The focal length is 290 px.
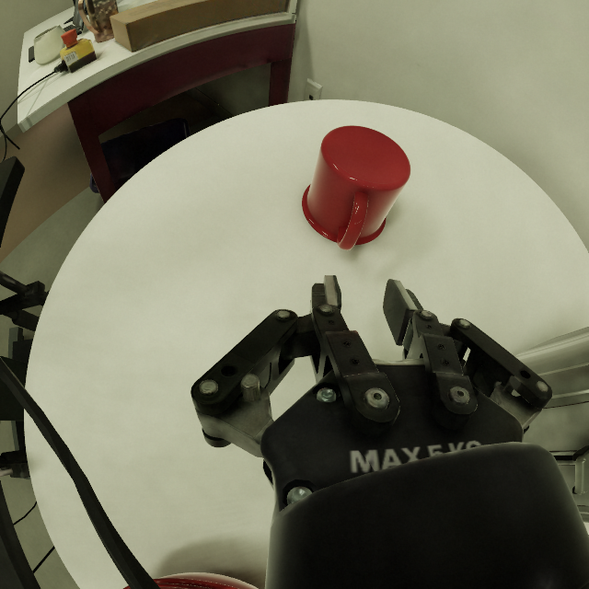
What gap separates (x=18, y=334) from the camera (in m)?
0.781

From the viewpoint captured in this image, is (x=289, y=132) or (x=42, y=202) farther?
(x=42, y=202)

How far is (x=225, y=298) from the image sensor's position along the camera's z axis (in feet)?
0.803

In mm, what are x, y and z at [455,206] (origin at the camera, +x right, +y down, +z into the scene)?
(205, -112, 317)

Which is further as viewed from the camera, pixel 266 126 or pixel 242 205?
pixel 266 126

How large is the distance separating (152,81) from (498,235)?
790 mm

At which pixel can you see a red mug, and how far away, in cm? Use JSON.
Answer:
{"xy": [377, 175], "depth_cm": 20.7}

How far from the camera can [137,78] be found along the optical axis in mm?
477

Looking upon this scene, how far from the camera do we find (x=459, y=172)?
0.344 m

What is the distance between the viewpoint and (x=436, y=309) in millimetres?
264

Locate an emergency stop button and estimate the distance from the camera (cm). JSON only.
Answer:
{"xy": [81, 55], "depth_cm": 36.3}

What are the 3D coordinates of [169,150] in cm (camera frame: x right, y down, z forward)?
(-15.2, -17.6, 29.9)

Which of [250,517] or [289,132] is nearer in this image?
[250,517]

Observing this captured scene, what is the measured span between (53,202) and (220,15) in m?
1.266

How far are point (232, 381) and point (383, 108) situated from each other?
46.2cm

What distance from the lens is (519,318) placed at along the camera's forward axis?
0.273 metres

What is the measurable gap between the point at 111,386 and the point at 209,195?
0.685 feet

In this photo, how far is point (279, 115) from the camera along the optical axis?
0.338 meters

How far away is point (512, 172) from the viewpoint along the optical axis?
37.4 centimetres
